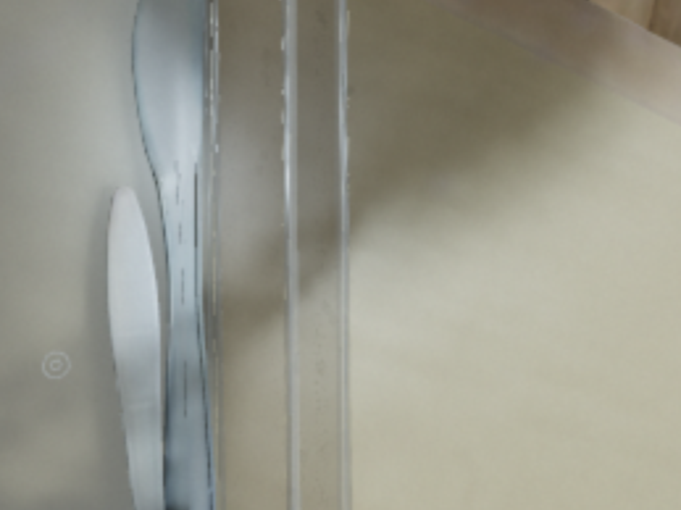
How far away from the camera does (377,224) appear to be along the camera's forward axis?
170mm

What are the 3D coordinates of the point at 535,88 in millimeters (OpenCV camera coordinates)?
(47, -45, 186)

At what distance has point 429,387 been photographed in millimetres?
184

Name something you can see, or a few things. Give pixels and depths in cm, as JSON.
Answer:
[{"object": "utensil", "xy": [132, 311], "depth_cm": 13.3}, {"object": "plastic knife", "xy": [185, 435], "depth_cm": 14.6}]

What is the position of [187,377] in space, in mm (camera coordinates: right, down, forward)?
(-35, 26, 143)

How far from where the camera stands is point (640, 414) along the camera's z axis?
0.714 feet

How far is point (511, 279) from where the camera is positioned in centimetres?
19.1

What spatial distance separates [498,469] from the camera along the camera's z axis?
198mm

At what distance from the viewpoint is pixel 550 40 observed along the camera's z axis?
186mm

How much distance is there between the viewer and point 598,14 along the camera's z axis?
0.647 ft

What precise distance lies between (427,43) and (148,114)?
75 mm

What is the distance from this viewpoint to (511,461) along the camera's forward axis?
20.0 cm
